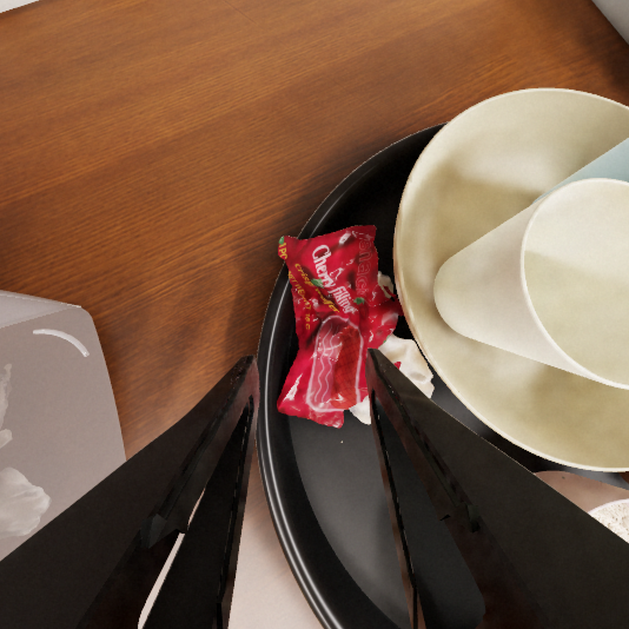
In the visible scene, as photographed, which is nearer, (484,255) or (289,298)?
(484,255)

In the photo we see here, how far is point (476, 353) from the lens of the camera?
0.574 feet

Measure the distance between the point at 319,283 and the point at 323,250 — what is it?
18mm

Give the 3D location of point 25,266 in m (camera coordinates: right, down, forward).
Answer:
(-0.184, -0.035, 0.170)

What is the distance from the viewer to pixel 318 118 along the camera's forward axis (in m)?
0.174

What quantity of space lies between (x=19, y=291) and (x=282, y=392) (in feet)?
0.583

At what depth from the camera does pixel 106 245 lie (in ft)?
0.563

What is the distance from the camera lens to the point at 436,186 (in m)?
0.165

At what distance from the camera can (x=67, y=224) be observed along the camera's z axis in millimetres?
170

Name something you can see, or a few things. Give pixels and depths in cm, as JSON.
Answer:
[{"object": "red wrapper", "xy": [328, 349], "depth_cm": 16.1}, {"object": "white cup", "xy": [581, 289], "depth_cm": 13.3}]

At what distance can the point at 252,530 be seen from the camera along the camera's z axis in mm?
181

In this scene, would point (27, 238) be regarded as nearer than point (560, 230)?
No

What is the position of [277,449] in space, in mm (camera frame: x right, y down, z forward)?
(-19, 68, 160)

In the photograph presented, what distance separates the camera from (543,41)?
180 mm

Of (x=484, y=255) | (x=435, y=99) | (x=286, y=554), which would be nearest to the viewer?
(x=484, y=255)

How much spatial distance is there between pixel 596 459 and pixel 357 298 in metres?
0.134

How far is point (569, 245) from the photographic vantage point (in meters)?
0.127

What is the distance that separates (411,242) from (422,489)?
0.136 metres
